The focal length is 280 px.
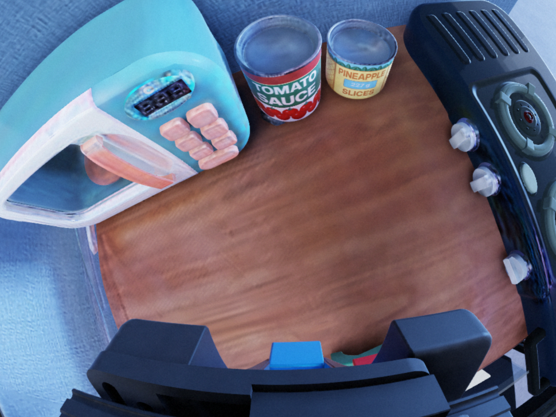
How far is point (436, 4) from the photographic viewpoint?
21.6 cm

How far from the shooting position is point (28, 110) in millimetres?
127

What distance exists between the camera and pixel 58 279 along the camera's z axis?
32.1 centimetres

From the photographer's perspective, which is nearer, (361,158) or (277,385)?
(277,385)

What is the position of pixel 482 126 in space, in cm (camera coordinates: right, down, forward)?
(18.5, -7.6, 19.5)

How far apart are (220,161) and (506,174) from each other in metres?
0.259

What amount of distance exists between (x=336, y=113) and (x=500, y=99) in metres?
0.168

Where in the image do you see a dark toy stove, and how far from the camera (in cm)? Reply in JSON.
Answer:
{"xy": [491, 63], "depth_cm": 19.8}

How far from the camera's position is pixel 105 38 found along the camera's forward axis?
12.5 cm

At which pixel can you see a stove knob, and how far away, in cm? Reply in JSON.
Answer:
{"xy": [481, 176], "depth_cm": 20.7}

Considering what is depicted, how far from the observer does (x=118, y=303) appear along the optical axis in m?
0.257

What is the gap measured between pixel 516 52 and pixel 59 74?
432mm

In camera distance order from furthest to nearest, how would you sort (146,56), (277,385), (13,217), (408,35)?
1. (408,35)
2. (13,217)
3. (146,56)
4. (277,385)

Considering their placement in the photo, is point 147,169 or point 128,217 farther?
point 128,217

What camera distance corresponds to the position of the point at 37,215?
0.605 ft

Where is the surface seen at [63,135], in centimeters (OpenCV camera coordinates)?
(-12.5, -4.2, 12.3)

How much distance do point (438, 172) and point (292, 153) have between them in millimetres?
143

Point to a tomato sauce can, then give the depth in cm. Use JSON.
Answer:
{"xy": [281, 84], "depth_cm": 19.5}

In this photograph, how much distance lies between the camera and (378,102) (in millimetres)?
252

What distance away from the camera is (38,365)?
9.13 inches
